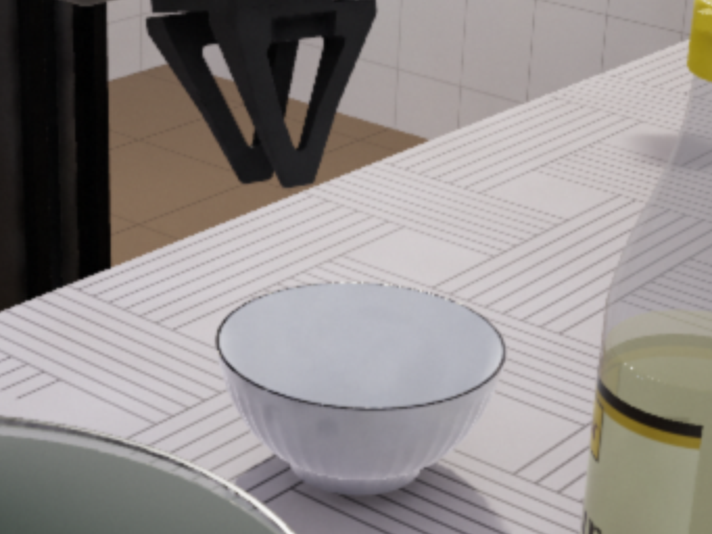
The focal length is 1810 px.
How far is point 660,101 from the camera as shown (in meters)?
1.208

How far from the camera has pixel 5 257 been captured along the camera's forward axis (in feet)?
5.030

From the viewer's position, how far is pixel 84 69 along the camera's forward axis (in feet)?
4.969

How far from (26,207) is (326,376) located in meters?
0.788

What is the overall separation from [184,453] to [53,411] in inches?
2.64

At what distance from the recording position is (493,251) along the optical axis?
0.958m

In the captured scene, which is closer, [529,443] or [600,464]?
[600,464]

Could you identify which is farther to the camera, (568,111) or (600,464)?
(568,111)

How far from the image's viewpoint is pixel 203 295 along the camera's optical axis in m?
0.892

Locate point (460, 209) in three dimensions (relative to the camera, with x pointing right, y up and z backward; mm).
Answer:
(58, 32, -1011)

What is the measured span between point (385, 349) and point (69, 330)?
0.165 metres

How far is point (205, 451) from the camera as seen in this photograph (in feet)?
2.466

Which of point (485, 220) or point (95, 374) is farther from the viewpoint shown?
point (485, 220)

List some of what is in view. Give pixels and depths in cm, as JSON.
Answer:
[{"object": "white bowl", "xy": [368, 397], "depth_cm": 76.9}]

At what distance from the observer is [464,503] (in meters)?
0.724

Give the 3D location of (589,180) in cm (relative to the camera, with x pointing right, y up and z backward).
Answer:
(13.7, 5.1, -106.3)

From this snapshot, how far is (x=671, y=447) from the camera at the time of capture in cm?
54.0

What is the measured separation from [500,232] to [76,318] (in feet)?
0.813
